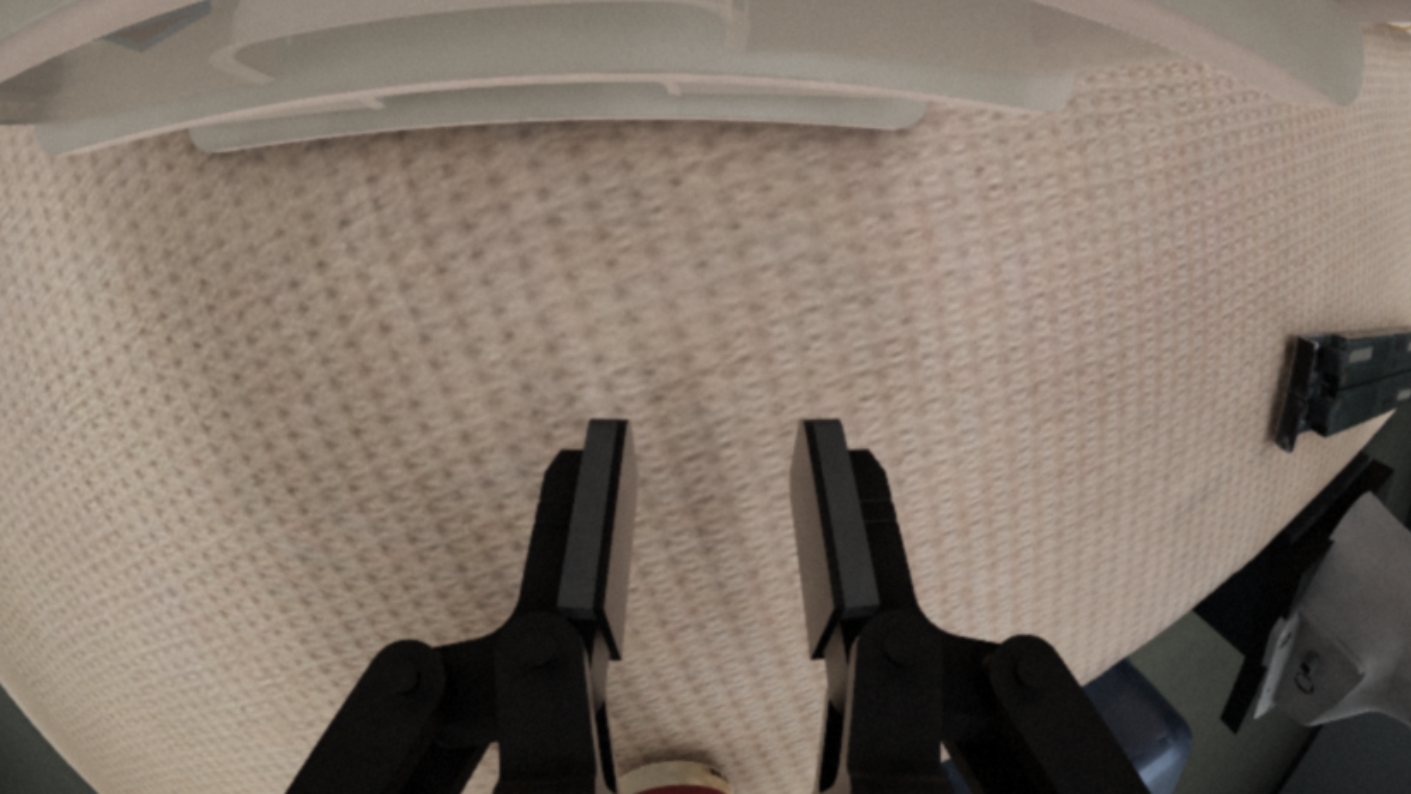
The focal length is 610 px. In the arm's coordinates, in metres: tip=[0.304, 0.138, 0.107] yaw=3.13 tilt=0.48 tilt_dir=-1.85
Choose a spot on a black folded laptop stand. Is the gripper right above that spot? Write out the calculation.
Black folded laptop stand: pixel (1346, 389)
Where the gripper would land: (675, 365)
Error right in the image ≈ 0.388 m
Error up in the image ≈ -0.024 m
Image right, in the arm's axes = (cos(yaw), sin(yaw)) = (cos(3.13), sin(3.13)) = (-1.000, 0.012)
Image up, in the arm's axes = (-sin(yaw), cos(yaw)) = (-0.012, -1.000)
Move = error right × image right + error up × image up = 0.388 × (-1.000, 0.012) + (-0.024) × (-0.012, -1.000) = (-0.388, 0.029) m
New position = tip + move = (0.304, 0.138) + (-0.388, 0.029) = (-0.084, 0.167) m
Length of the move = √((-0.388)² + 0.029²) = 0.389 m
Lined up (within 0.02 m)? 0.389 ≥ 0.02, so no
